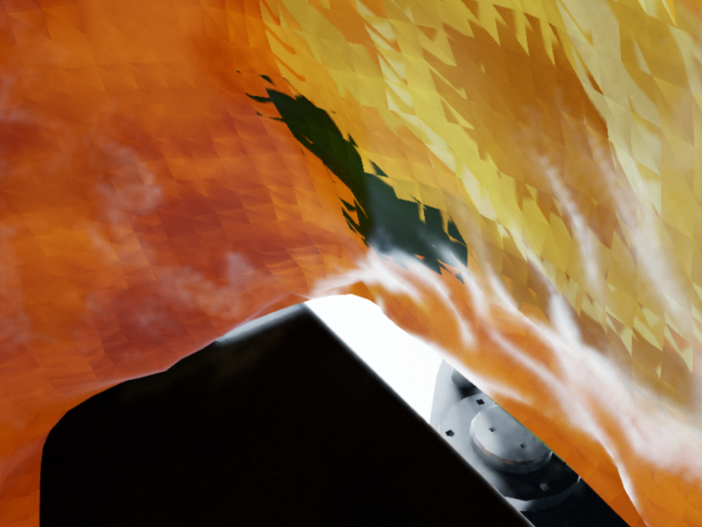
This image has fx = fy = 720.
### Which one is more distant from the lens: the point at (392,286) or the point at (638,113)?
That's the point at (392,286).

### From the camera's point of view, how much farther is the point at (238,102) than the point at (525,153)?
The gap is 3.4 cm.

### Depth ordering question: the point at (439,505) in front of the point at (556,66) relative to the camera? (Y/N)
N

### The point at (311,494): more than 10 cm from the lens or not? (Y/N)
Y

